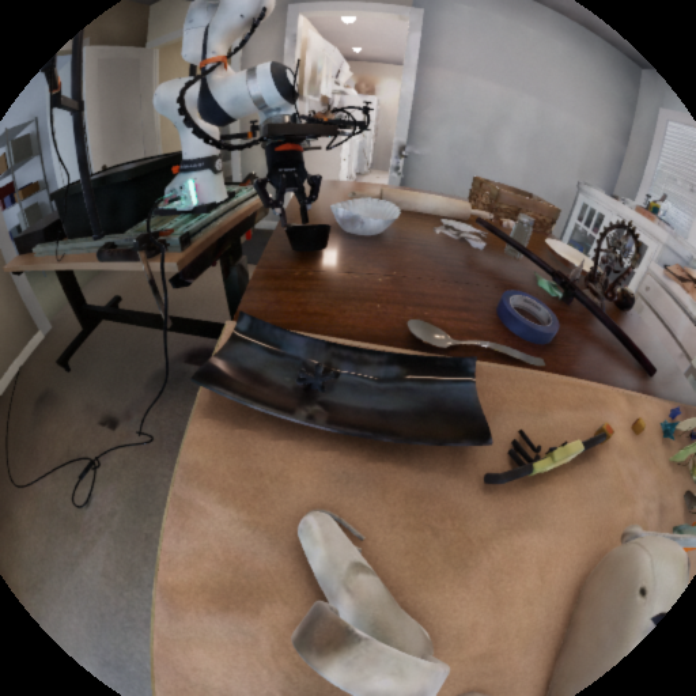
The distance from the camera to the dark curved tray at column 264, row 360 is 0.278 metres.
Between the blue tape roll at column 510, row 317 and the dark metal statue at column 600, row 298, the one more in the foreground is the blue tape roll.
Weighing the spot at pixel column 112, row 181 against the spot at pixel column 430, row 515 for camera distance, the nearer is the spot at pixel column 430, row 515.
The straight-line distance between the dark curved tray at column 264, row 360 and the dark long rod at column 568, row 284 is 0.576 metres.
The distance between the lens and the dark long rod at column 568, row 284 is 0.450 metres.
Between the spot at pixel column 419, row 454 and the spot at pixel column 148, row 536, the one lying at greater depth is the spot at pixel column 148, row 536.
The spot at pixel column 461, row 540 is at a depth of 0.179 metres.
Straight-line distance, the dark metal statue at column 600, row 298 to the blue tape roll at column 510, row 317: 0.336 metres.
